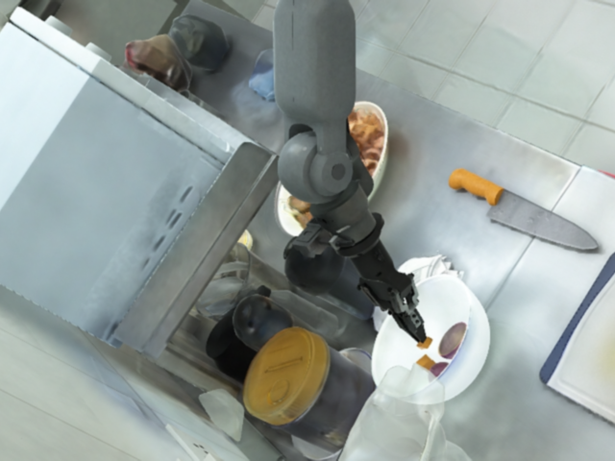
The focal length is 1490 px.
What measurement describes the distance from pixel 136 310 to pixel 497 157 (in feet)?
1.979

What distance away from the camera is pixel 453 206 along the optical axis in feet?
7.448

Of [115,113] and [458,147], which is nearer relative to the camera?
[115,113]

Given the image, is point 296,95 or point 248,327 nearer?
point 296,95

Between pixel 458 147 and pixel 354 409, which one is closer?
pixel 354 409

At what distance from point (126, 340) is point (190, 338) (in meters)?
0.554

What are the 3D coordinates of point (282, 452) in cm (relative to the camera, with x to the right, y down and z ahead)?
(-3.5, 30.3, 203.4)

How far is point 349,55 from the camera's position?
189.7cm

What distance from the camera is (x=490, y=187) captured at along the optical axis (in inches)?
86.42

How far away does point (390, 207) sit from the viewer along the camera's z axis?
7.842ft

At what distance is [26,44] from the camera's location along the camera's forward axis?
215.3 centimetres

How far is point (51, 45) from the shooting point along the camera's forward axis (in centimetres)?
207.9

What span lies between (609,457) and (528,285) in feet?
1.092

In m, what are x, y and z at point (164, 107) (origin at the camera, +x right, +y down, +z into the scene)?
(-0.189, -0.163, 1.981)

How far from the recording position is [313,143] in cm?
192.1

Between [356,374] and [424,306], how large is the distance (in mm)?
139

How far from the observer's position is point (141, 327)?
6.679 feet
